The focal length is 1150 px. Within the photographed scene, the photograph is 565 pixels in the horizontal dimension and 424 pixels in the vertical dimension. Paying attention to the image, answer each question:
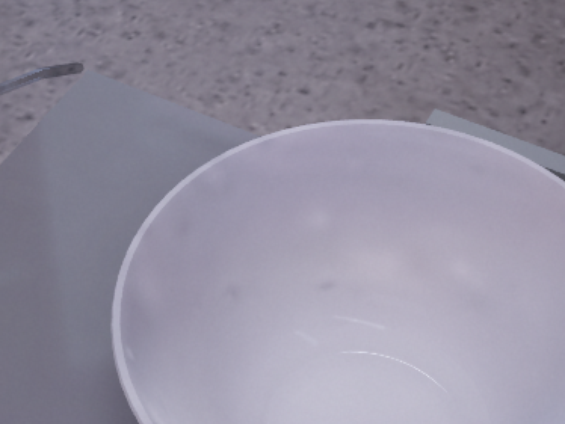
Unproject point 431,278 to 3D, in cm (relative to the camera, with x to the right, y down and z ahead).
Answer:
(4.1, 1.8, 32.0)

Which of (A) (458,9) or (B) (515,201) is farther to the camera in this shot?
(A) (458,9)

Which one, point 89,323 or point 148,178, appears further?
point 148,178

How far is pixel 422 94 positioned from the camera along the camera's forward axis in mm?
1710

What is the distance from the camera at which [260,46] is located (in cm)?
178.0

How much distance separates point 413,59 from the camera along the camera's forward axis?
176.3 centimetres

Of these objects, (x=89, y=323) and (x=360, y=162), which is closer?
(x=360, y=162)

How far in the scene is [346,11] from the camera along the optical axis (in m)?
1.839

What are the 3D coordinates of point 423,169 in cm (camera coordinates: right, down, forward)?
(3.7, -1.1, 30.9)

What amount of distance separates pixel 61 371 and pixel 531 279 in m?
0.136

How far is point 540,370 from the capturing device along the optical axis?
29.7 centimetres

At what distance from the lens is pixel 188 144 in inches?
15.65

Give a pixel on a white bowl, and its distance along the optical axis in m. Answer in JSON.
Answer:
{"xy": [286, 302], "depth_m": 0.321}

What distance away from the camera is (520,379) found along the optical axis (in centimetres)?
30.3

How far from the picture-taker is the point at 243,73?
173.6cm

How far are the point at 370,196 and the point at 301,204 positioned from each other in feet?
0.063

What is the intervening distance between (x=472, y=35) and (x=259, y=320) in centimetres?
154.5
